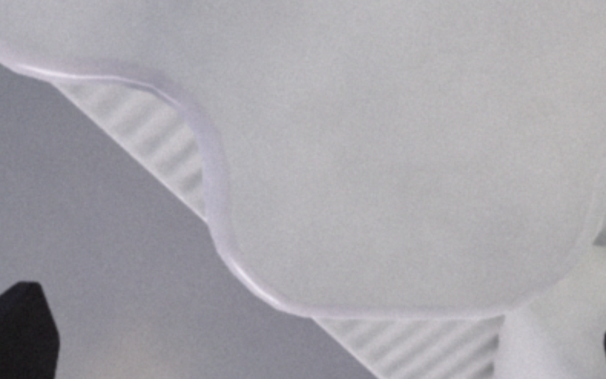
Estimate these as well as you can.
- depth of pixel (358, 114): 84 millimeters
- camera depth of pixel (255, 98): 83 millimeters
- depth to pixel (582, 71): 84 millimeters
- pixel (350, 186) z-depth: 88 millimeters
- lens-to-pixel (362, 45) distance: 81 millimeters
